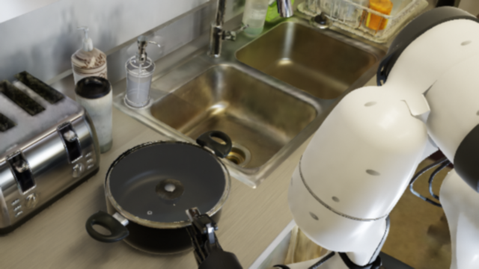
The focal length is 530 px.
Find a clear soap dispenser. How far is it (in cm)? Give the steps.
Location: (141, 81)
Edge pixels: (126, 82), (151, 82)
Span in the image = 151 - 126 = 25 px
Real span ≈ 6.3 cm
Distance from the camera = focal length × real span / span in the image = 530 × 6.3 / 25 = 133.6 cm
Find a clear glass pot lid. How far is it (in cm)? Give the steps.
Location: (182, 169)
Edge pixels: (106, 184), (231, 184)
Span in the image = 231 - 106 = 125 px
Real span ≈ 25.0 cm
Distance from the camera = focal length × real span / span in the image = 530 × 25.0 / 125 = 106.0 cm
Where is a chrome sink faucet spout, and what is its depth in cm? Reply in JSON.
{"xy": [286, 8], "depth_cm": 147.6}
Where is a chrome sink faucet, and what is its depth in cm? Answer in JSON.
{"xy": [221, 34], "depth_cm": 162.1}
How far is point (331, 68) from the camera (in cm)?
189.4
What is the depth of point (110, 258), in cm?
105.1
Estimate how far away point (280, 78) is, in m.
1.914
